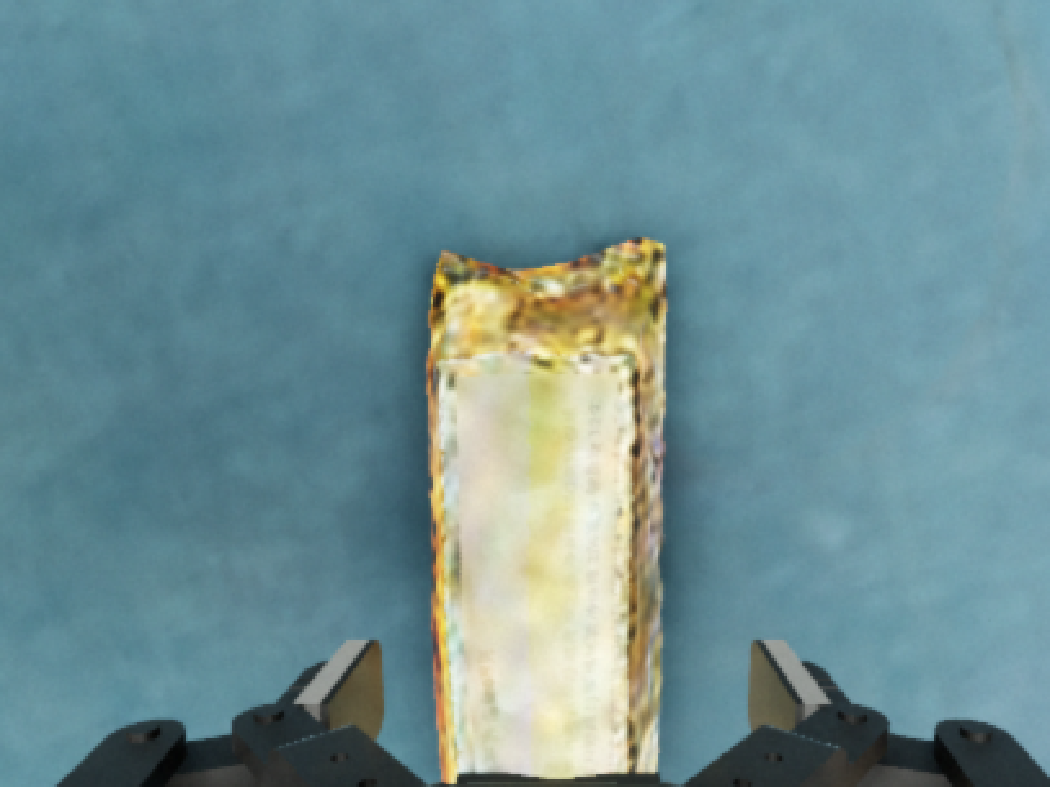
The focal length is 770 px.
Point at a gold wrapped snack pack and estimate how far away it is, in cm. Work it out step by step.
Position in the image: (512, 661)
Edges: (430, 510), (662, 510)
Span in pixels = 662 - 430 = 232 px
Physical span ≈ 6.3 cm
Depth = focal length × physical span / span in pixels = 770 × 6.3 / 232 = 20.9 cm
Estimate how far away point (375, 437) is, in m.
0.222
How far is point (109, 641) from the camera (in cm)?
23.2
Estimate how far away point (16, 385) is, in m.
0.218
